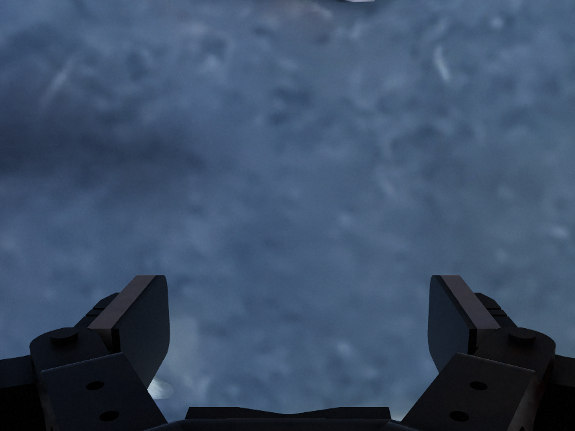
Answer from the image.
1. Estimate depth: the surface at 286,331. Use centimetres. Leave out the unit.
29.4
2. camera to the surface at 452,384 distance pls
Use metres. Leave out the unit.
0.081
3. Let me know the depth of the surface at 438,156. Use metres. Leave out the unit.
0.268
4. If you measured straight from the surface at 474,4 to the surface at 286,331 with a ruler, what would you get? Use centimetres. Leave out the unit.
18.1
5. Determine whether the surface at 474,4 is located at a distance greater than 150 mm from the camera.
yes
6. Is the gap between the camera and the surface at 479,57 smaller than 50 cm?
yes
